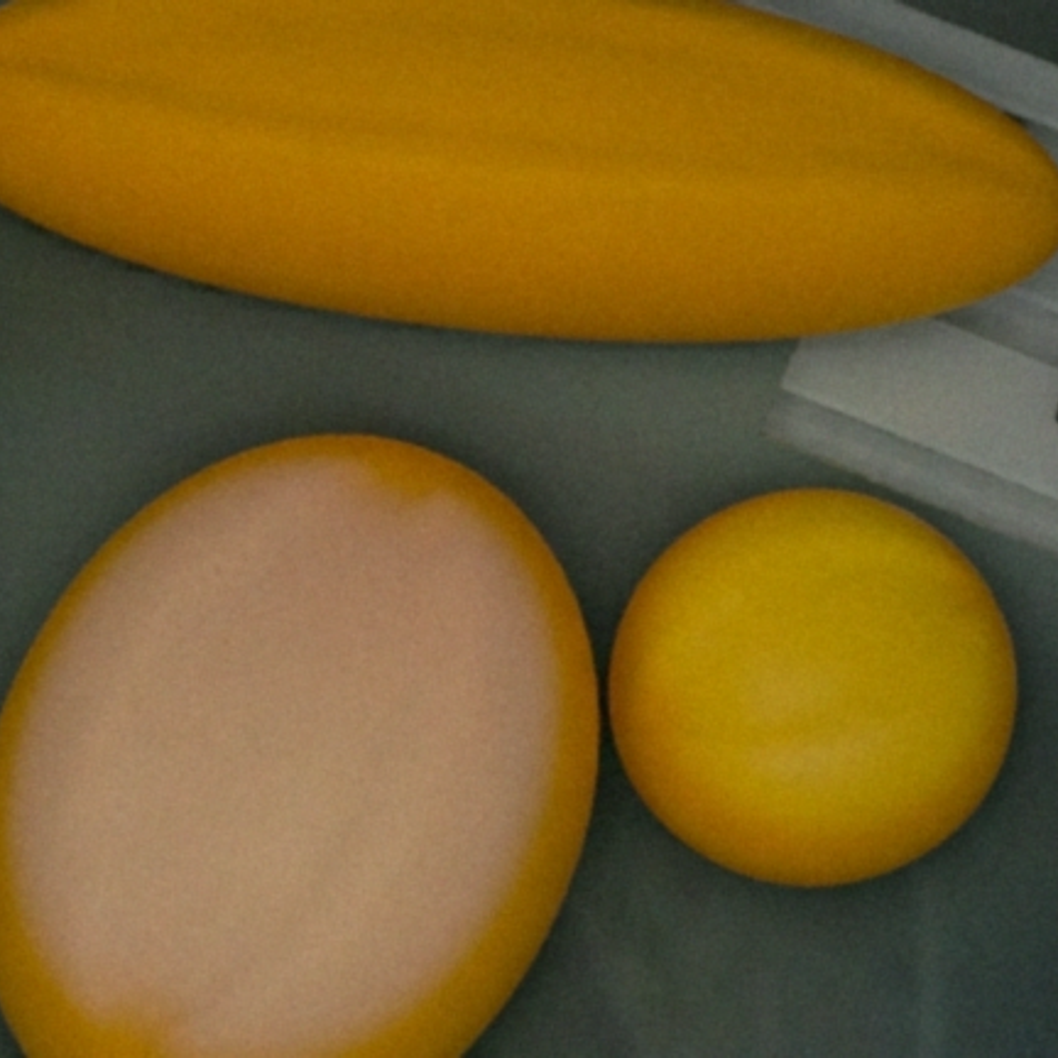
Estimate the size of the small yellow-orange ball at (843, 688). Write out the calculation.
Actual size ≈ 6.3 cm
Opposite edges: (610, 688), (1016, 688)
Size in pixels = 1016 - 610 = 406 px
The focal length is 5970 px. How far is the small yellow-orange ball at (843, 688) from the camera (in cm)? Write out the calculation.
Distance = focal length * actual size / size in pixels = 5970 * 6.3 / 406 = 92.6 cm
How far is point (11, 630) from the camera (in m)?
0.942
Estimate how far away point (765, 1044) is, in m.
0.920
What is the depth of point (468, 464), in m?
0.950
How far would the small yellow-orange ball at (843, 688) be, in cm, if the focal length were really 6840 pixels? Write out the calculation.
Distance = focal length * actual size / size in pixels = 6840 * 6.3 / 406 = 106.1 cm
